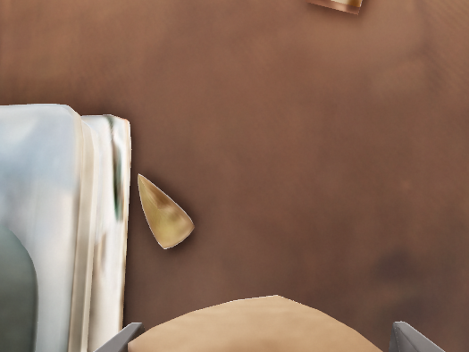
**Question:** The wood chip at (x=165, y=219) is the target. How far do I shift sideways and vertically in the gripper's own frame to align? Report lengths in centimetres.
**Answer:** left by 4.4, down by 1.2

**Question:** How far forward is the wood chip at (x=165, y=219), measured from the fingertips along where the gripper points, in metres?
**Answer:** 0.087

